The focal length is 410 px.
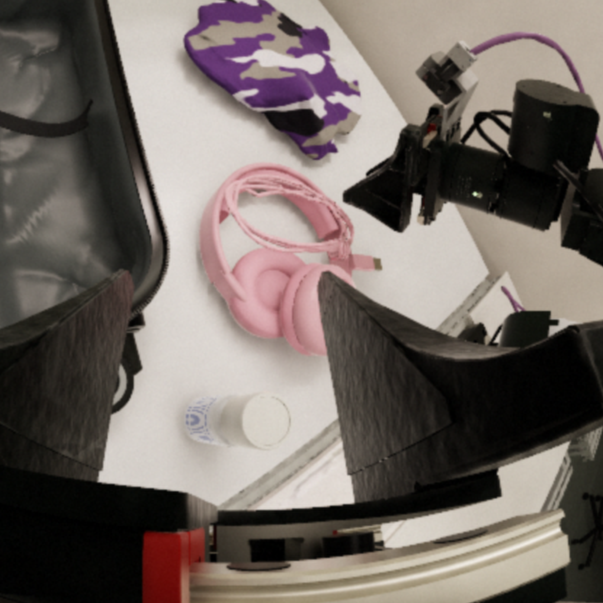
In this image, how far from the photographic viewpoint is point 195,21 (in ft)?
1.60

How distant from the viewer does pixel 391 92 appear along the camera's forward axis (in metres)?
0.73

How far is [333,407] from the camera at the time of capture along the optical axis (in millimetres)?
447

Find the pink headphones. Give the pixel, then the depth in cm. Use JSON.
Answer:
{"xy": [278, 291], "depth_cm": 40.0}

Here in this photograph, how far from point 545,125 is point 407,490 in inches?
11.27

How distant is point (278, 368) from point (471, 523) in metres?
0.38

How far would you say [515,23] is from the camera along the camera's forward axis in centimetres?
50.1

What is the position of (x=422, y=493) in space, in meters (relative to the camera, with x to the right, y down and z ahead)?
(0.024, 0.039, 0.074)

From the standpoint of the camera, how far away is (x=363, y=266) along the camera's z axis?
1.469 ft

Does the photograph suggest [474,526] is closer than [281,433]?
No

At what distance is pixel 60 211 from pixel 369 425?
33.0 cm

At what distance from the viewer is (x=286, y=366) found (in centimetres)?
42.8

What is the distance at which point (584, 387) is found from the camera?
0.115 ft

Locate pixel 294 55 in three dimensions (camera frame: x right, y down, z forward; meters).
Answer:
(-0.004, -0.355, 0.519)

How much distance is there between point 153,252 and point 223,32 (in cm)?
37.1

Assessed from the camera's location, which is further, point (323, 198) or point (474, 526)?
point (474, 526)

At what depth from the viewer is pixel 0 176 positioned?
11.18 inches

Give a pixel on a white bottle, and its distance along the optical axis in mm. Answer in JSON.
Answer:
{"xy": [201, 409], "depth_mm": 312}

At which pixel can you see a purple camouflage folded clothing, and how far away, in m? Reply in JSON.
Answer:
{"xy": [250, 55], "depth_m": 0.467}

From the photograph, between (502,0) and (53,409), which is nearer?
(53,409)
